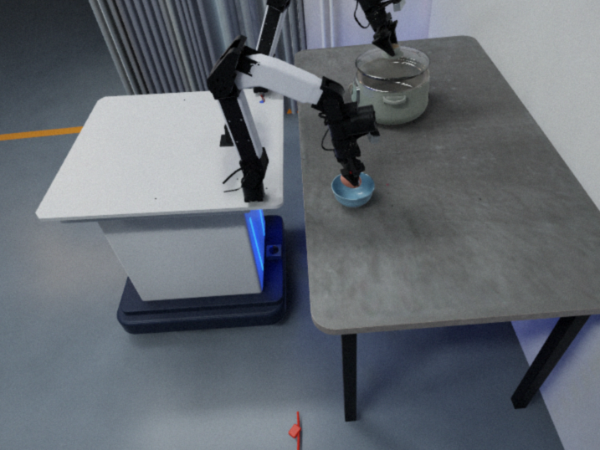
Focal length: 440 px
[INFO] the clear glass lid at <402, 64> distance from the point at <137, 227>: 1.00 m
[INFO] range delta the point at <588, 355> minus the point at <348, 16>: -1.23 m
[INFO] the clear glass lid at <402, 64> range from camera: 1.37 m
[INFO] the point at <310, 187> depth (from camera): 1.31 m
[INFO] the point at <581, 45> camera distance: 1.18 m
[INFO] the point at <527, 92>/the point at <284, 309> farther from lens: the point at <284, 309>
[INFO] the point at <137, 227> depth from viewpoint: 1.49 m
